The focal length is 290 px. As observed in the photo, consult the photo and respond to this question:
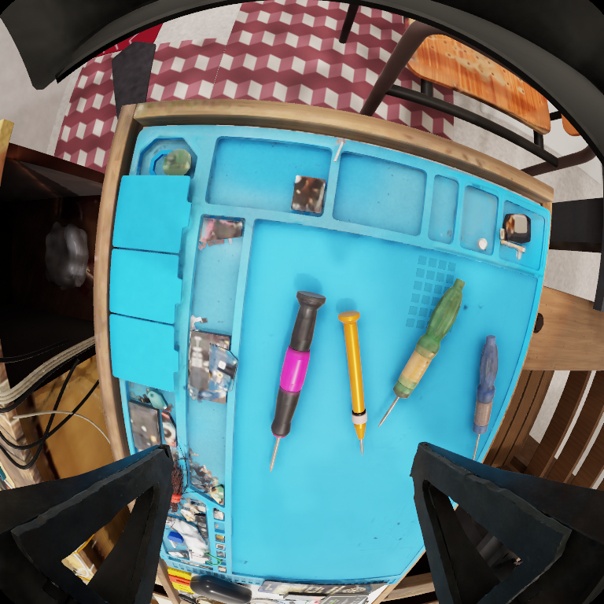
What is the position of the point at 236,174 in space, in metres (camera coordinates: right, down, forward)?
(-0.040, -0.077, 0.159)

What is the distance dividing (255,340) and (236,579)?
0.337 meters

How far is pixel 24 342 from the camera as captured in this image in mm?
346

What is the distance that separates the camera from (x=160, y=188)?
0.150 meters

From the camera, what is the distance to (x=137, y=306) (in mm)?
163

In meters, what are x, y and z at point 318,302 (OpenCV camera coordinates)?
(0.009, 0.000, 0.157)

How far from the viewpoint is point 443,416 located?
0.629ft

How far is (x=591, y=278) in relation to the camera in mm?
940

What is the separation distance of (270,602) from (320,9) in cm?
167.2

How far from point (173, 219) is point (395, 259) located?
137 mm

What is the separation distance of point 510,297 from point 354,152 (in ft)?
0.501

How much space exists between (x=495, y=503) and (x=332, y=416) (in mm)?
155

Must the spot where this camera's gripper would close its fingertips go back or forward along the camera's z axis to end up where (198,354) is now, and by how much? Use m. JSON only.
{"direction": "forward", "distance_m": 0.091}

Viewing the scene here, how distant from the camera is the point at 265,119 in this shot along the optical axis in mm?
146

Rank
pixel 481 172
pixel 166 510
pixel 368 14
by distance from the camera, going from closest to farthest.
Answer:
pixel 166 510 < pixel 481 172 < pixel 368 14

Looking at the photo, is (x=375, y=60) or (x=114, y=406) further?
(x=375, y=60)

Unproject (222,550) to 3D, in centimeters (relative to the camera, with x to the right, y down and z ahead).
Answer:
(-8.4, 26.3, 21.6)

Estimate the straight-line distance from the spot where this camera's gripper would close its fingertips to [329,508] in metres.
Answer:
0.180

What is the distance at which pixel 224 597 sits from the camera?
209 mm

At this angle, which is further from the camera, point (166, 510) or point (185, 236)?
point (185, 236)

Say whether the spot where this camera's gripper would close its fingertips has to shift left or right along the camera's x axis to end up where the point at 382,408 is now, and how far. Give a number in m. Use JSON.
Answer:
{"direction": "right", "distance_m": 0.061}

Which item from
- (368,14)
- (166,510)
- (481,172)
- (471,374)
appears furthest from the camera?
(368,14)

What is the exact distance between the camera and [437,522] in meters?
0.062

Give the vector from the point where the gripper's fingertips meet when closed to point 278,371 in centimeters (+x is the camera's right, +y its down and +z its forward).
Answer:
(-1.2, -0.9, 9.8)

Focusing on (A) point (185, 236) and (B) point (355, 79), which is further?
(B) point (355, 79)

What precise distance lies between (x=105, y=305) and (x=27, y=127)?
1.294 m

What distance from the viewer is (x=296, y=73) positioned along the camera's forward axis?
77.9 cm
